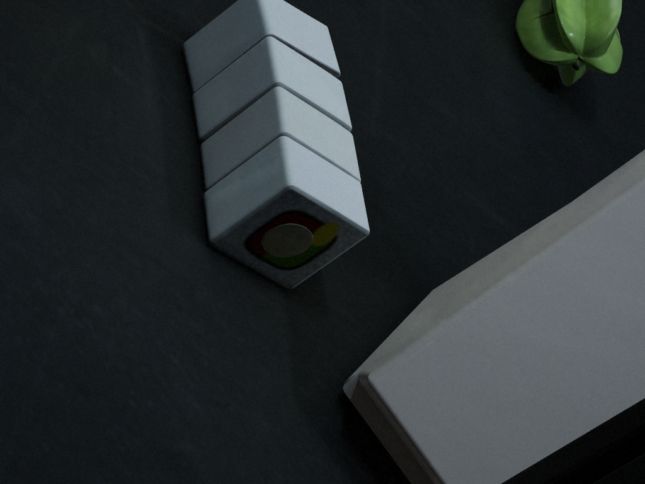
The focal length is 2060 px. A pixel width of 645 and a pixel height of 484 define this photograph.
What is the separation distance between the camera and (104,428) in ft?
1.808

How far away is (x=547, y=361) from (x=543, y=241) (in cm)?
4.2

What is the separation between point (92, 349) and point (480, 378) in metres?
0.126

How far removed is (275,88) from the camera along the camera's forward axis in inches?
25.58

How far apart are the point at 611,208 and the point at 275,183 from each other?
103 mm

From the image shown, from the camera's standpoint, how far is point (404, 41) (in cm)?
83.7

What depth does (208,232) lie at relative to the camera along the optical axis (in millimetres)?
641

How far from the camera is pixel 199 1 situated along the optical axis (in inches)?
28.44

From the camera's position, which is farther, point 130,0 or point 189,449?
point 130,0

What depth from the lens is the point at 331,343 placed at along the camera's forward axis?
66.5cm

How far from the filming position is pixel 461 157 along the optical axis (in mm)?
819

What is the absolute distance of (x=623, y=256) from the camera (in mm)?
630

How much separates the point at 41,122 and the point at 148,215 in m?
0.044

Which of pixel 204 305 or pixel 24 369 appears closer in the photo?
pixel 24 369

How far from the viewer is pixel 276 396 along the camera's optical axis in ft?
2.047

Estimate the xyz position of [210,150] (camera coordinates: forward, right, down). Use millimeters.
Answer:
(660, -36, -29)

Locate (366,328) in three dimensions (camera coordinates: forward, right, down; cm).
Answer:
(68.8, 1.5, 2.9)

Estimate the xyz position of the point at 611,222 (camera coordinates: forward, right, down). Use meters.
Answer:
(0.630, 0.088, -0.006)

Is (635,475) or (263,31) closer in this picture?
(635,475)

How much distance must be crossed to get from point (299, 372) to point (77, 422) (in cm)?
11.3

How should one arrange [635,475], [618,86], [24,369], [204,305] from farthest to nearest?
[618,86]
[204,305]
[24,369]
[635,475]

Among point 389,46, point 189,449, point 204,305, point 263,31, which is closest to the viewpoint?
point 189,449
